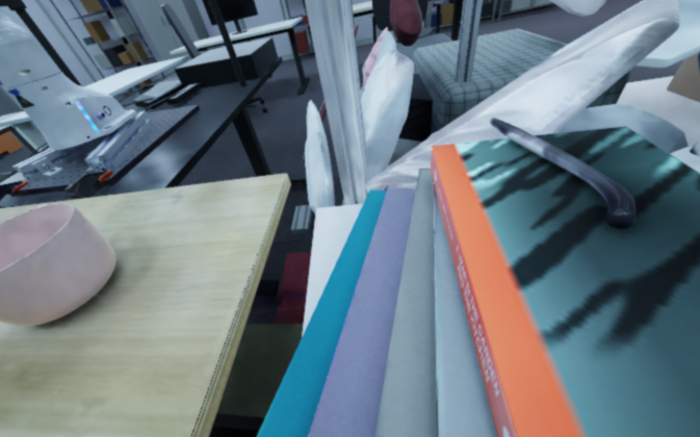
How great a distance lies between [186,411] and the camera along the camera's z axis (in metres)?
0.20

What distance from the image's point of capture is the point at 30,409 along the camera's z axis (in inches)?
8.44

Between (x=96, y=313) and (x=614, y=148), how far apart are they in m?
0.51

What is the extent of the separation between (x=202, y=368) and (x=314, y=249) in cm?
19.5

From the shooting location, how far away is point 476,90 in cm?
55.3

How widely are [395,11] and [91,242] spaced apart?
0.64 meters

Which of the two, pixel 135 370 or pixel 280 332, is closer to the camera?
pixel 135 370

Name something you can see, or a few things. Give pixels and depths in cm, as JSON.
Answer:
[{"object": "dark curved rod", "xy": [625, 206], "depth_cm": 14.6}]

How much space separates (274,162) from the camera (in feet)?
6.84

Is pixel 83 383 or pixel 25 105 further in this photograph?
pixel 25 105

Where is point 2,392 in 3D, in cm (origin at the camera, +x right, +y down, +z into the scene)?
(-33.0, 16.4, 22.8)

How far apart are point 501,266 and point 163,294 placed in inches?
13.12

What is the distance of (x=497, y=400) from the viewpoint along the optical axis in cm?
10.7

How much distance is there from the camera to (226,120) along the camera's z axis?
78.3 cm

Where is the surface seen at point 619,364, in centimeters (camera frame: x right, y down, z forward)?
(9.6, 5.3, 10.4)

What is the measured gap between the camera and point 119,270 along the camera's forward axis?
0.33 metres

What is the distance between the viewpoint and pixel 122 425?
0.653 feet

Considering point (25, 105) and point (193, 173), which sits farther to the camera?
point (193, 173)
